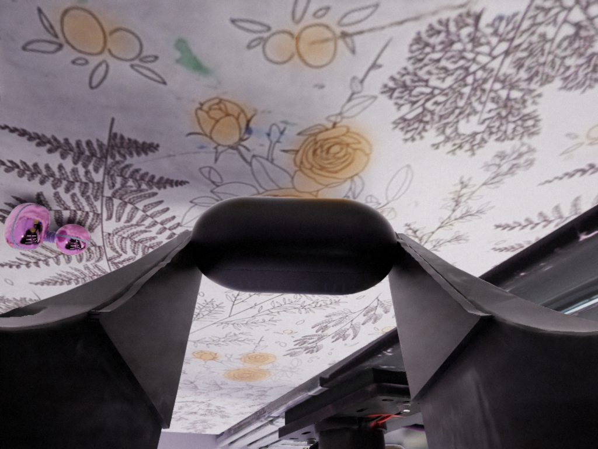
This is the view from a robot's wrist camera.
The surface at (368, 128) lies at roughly 139 mm from the camera.
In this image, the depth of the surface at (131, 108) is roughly 130 mm.
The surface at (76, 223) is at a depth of 176 mm.
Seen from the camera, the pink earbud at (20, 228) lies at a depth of 153 mm.
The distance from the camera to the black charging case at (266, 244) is 124 mm.
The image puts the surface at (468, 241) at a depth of 197 mm.
